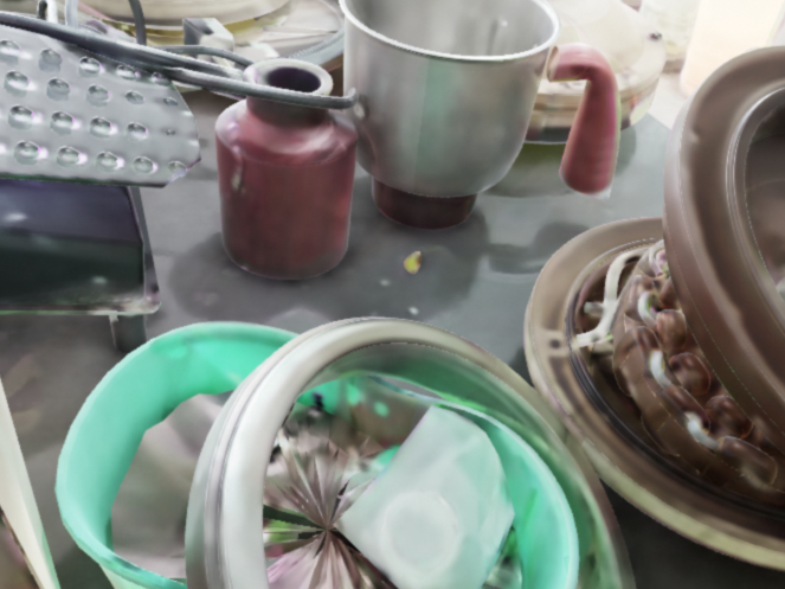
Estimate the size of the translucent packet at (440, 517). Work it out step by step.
Actual size ≈ 4.9 cm
Edges: (389, 580), (496, 451)
Apparent size = √((496 − 389)² + (580 − 451)²) = 168 px
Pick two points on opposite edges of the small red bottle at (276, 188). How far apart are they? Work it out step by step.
Actual size ≈ 6.4 cm
Edges: (217, 183), (352, 196)
Apparent size = √((352 − 217)² + (196 − 183)²) = 136 px
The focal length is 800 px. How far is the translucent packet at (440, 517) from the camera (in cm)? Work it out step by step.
Depth = focal length × actual size / apparent size = 800 × 4.9 / 168 = 23.3 cm
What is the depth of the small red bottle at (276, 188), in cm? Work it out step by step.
Depth = focal length × actual size / apparent size = 800 × 6.4 / 136 = 37.6 cm
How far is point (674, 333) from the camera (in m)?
0.31
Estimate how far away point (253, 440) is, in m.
0.20
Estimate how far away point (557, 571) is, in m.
0.23
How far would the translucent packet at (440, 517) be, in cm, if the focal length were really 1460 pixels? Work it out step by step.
Depth = focal length × actual size / apparent size = 1460 × 4.9 / 168 = 42.6 cm
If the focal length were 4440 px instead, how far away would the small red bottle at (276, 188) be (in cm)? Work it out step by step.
Depth = focal length × actual size / apparent size = 4440 × 6.4 / 136 = 208.9 cm
